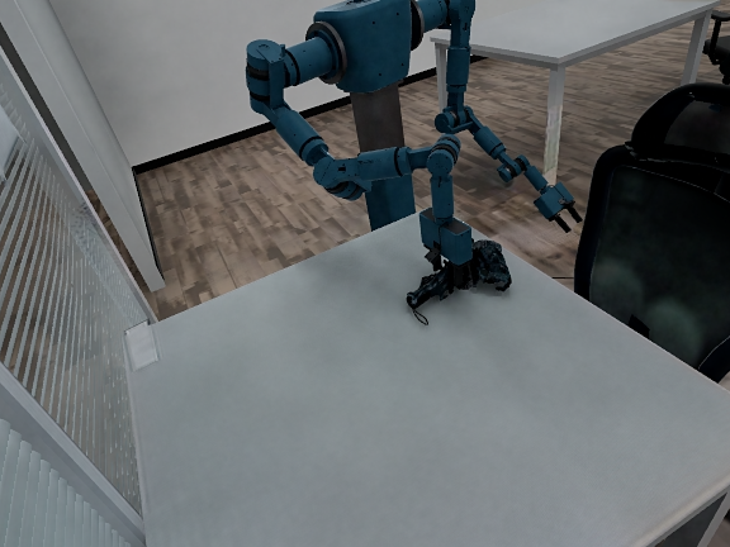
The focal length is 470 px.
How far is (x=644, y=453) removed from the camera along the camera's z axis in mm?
789

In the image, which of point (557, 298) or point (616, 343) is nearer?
point (616, 343)

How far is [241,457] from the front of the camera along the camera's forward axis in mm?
898

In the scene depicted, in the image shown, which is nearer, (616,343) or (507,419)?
(507,419)

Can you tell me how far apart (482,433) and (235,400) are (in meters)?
0.52

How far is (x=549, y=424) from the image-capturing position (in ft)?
2.81

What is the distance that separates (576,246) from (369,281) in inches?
63.69

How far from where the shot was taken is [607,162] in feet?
3.70

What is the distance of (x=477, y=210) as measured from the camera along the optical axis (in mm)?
2904

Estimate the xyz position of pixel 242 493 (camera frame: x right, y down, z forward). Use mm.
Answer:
(-220, 394, 839)

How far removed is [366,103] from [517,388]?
3.437 ft

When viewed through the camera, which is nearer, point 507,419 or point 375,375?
point 507,419

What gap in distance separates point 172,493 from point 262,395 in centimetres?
24.7

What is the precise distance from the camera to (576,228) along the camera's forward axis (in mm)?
2595

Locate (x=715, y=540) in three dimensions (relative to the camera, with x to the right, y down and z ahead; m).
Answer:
(0.958, 0.731, 1.331)

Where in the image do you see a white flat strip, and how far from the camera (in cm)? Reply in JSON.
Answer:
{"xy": [136, 338], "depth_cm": 123.3}

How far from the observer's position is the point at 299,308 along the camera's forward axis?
122.7cm

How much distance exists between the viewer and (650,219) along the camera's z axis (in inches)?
42.38
